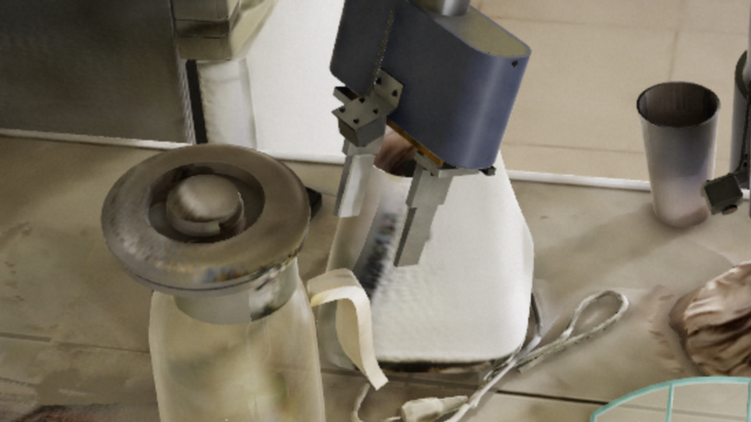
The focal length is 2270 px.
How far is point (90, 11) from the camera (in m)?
1.960
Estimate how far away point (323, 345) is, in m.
1.705
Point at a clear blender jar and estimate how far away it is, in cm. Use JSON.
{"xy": [235, 393], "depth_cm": 151.4}
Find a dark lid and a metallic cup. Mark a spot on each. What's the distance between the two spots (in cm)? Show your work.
Dark lid: pixel (176, 228), depth ≈ 147.2 cm
Metallic cup: pixel (677, 113), depth ≈ 182.3 cm
Difference in the image plane ≈ 37.5 cm
Depth difference = 182.3 − 147.2 = 35.1 cm
Straight-line distance = √(difference in the image plane² + depth difference²) = √(37.5² + 35.1²) = 51.4 cm
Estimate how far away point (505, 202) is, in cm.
168.3
